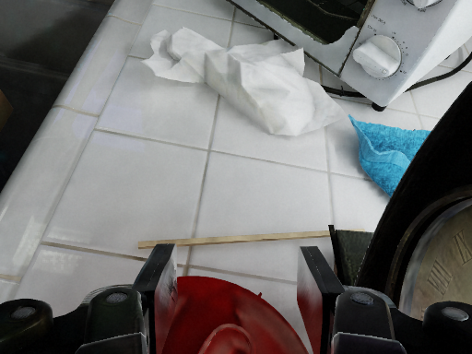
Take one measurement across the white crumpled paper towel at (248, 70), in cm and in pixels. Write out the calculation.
Actual size ≈ 18.3 cm
Endpoints: (174, 33), (342, 118)
Size in the image = √((342 − 174)² + (118 − 33)²) = 188 px
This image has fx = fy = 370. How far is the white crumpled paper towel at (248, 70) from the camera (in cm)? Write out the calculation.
Depth = focal length × actual size ÷ size in the image = 370 × 18.3 ÷ 188 = 36.0 cm
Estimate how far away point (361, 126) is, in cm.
36.4
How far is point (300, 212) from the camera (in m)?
0.309
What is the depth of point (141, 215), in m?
0.282
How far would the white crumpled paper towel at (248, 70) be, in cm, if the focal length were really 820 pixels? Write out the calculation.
Depth = focal length × actual size ÷ size in the image = 820 × 18.3 ÷ 188 = 79.8 cm
